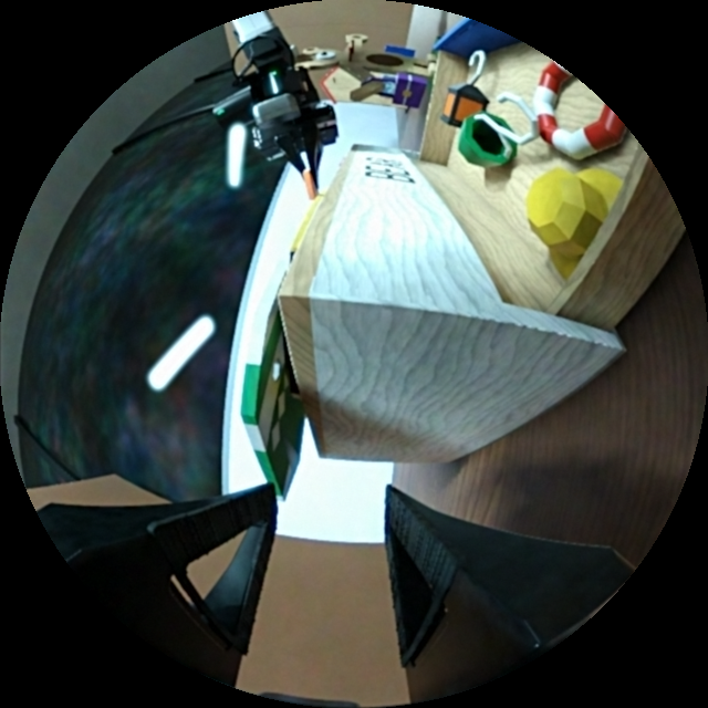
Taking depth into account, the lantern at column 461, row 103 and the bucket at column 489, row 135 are 55 mm apart.
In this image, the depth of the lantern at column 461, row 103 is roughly 121 mm.
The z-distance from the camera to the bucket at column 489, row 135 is 117 mm.
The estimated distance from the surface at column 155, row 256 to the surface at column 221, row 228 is 276 mm.
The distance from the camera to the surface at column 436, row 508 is 235 mm.
